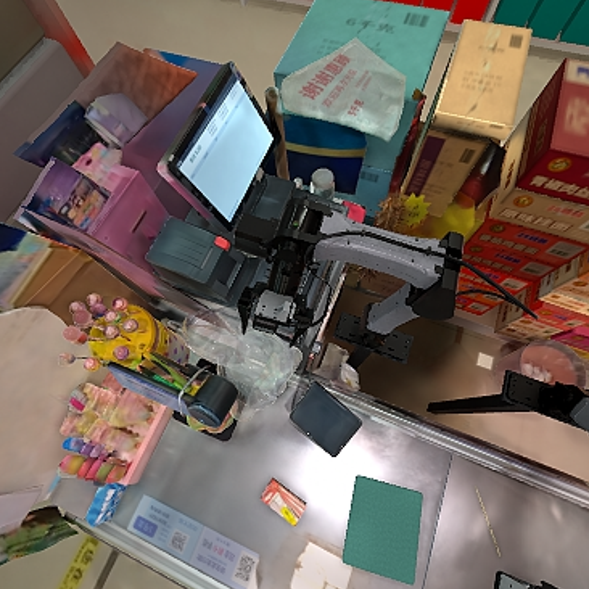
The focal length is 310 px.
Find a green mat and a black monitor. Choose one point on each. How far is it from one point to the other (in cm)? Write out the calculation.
Green mat: at (382, 536), depth ≈ 71.2 cm
Black monitor: at (221, 153), depth ≈ 66.3 cm
Gap in the image plane ≈ 92.2 cm
Depth gap = 71.2 - 66.3 = 4.9 cm
Distance = sqrt(gap in the image plane^2 + depth gap^2) = sqrt(92.2^2 + 4.9^2) = 92.3 cm
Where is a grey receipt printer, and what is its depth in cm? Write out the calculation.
Position in the image: (203, 251)
Opposite edges: (154, 240), (241, 279)
Size in pixels = sqrt((241 - 154)^2 + (279 - 240)^2) = 95 px
Real size ≈ 21.2 cm
Distance from the camera = focal length * real size / size in pixels = 310 * 21.2 / 95 = 69.2 cm
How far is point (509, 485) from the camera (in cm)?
76.3
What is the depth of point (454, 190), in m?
0.870
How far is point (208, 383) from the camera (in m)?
0.587
